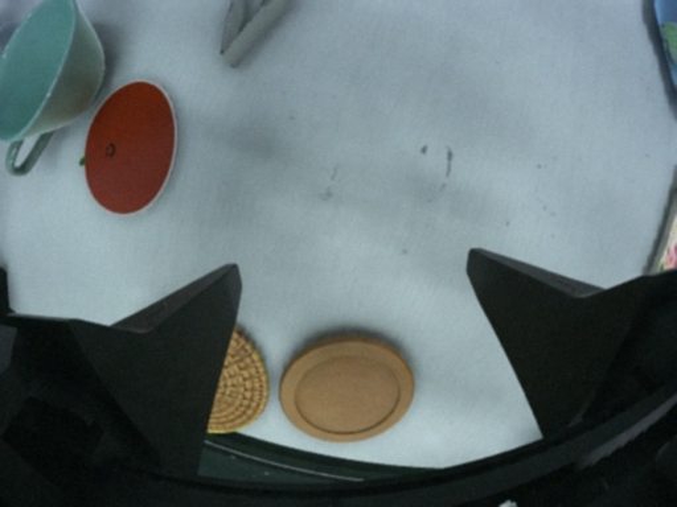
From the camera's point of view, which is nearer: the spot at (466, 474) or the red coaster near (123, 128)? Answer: The spot at (466, 474), it seems.
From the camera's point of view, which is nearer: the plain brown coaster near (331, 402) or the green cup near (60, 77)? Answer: The green cup, it seems.
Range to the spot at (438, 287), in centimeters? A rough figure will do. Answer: The camera is 18 cm from the spot at (438, 287).
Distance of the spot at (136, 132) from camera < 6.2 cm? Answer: No.
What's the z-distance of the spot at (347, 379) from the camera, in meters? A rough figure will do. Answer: The camera is 0.18 m from the spot at (347, 379).
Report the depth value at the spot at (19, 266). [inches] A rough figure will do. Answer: It's 6 in away.
